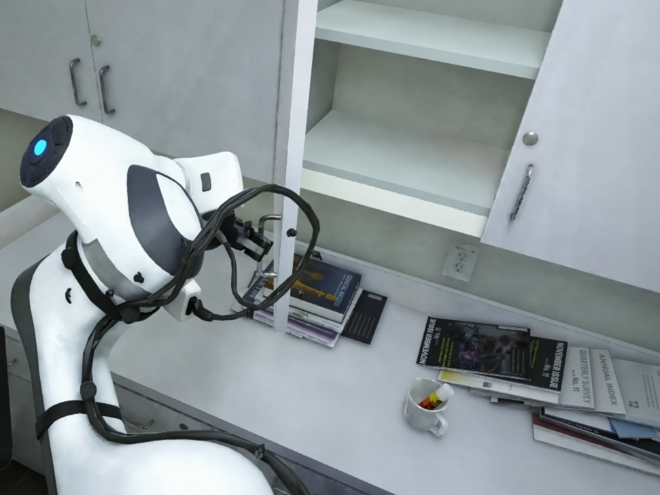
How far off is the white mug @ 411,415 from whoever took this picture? Around 1.20 metres.
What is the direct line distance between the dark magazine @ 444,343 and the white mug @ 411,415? Around 0.29 metres.
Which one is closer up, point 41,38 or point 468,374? Point 41,38.
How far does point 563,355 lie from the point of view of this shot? Around 1.35 metres.
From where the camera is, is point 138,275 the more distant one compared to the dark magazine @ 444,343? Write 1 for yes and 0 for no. 0
